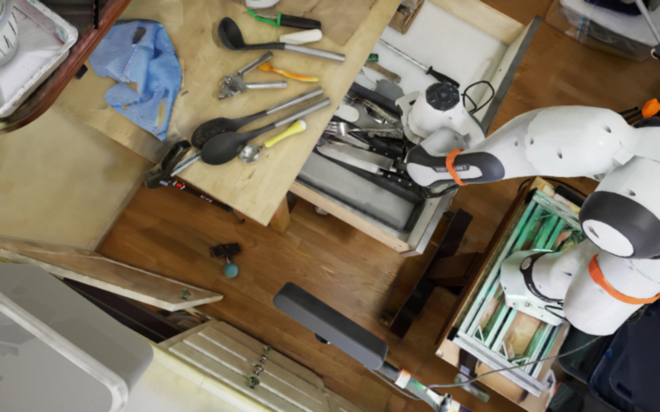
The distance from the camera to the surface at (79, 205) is 1.57 metres.
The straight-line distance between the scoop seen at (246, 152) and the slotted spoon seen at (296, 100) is 0.18 metres.
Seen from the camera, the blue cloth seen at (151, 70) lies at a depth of 1.05 metres.
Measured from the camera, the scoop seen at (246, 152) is 1.05 metres away.
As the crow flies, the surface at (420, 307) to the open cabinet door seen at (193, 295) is 0.92 metres.
